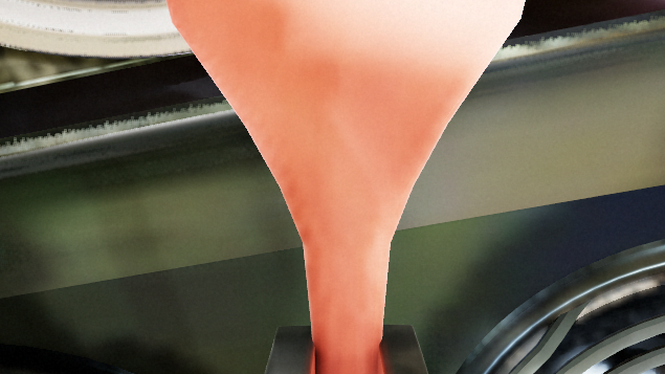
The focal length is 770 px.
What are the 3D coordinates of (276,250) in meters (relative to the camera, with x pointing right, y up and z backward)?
(-0.016, -0.018, -0.222)

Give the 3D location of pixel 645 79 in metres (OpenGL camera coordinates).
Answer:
(0.078, 0.027, -0.192)

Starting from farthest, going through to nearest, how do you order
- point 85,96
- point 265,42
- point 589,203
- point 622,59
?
point 85,96 → point 589,203 → point 622,59 → point 265,42

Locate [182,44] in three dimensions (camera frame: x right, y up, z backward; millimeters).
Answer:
(-47, 45, -244)

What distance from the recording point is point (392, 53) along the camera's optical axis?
0.115m

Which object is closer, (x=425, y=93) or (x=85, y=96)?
(x=425, y=93)

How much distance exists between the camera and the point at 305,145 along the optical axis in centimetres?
11.9

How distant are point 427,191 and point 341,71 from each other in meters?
0.100

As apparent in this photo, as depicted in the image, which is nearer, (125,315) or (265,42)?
(265,42)

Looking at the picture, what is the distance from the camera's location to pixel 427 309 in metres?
0.230

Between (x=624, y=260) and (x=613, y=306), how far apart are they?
35 millimetres

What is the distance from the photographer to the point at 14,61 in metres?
0.261

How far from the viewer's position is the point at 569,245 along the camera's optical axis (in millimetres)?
219

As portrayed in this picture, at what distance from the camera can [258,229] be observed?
8.59 inches

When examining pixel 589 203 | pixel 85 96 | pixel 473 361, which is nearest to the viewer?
pixel 589 203

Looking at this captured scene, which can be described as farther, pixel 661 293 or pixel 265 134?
pixel 661 293

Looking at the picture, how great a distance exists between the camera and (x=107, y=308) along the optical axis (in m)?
0.232

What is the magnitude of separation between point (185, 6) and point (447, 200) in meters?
0.117

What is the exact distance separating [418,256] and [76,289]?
0.332 ft

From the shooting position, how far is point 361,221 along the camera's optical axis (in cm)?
12.2

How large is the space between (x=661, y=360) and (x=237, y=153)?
0.135 metres

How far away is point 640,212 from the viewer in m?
0.215
